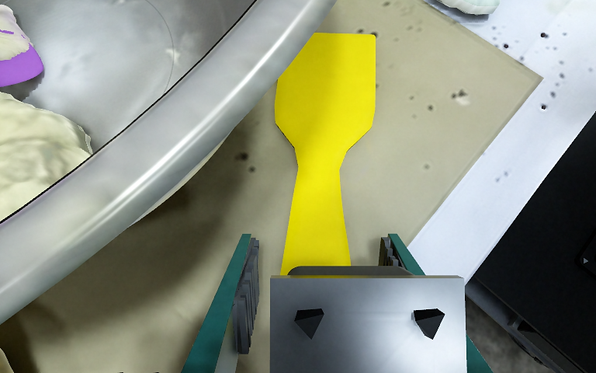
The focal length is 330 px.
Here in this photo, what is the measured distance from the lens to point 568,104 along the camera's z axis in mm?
199

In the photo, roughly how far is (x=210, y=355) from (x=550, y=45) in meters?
0.264

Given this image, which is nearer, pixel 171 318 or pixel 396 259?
pixel 396 259

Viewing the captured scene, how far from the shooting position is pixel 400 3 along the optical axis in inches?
8.74

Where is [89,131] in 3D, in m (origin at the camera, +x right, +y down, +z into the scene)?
(-0.120, -0.032, 0.188)

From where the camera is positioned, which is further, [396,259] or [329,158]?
[329,158]

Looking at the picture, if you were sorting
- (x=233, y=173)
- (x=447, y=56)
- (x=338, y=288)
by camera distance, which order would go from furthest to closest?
(x=447, y=56)
(x=233, y=173)
(x=338, y=288)

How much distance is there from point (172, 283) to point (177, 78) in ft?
0.394

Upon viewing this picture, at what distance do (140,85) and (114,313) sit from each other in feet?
0.425

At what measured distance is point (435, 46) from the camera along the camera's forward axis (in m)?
0.211

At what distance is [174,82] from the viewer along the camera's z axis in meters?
0.198

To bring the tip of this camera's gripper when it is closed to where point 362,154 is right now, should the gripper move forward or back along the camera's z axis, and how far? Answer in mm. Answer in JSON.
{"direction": "forward", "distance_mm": 38}

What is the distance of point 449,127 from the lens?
19.2 cm

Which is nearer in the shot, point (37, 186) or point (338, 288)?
point (338, 288)

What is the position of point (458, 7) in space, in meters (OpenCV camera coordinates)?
(0.105, -0.117, 0.214)

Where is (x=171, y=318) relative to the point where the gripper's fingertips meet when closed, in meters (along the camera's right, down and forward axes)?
(-0.071, 0.031, 0.010)

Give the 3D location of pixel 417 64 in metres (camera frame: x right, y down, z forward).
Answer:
(0.076, -0.077, 0.206)

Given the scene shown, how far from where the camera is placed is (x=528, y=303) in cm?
57.7

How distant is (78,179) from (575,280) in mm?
780

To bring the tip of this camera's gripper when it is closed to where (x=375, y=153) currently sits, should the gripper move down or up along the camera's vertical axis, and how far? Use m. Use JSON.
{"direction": "up", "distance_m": 0.051}

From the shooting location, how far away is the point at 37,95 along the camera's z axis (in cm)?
19.6

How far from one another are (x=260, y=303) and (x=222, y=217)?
4.8 centimetres

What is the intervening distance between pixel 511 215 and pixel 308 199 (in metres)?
0.110

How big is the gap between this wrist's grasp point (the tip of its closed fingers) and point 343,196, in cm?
4.3

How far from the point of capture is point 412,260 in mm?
125

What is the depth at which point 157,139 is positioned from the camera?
0.150 ft

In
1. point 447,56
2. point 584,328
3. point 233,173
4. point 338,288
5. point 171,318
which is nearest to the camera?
point 338,288
